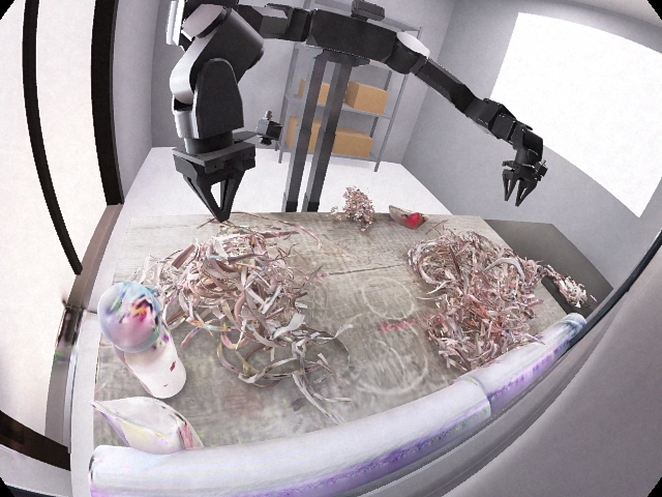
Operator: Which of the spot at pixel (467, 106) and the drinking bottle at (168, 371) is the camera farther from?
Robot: the spot at pixel (467, 106)
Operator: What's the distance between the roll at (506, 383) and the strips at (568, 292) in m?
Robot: 0.715 metres
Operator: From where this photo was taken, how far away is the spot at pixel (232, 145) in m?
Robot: 0.284 metres
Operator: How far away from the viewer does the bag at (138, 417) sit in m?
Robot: 0.190 metres
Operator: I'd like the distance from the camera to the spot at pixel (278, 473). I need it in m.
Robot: 0.206 metres
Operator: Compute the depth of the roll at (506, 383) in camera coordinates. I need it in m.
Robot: 0.346 metres
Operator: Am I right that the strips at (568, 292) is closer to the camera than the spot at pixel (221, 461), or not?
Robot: no
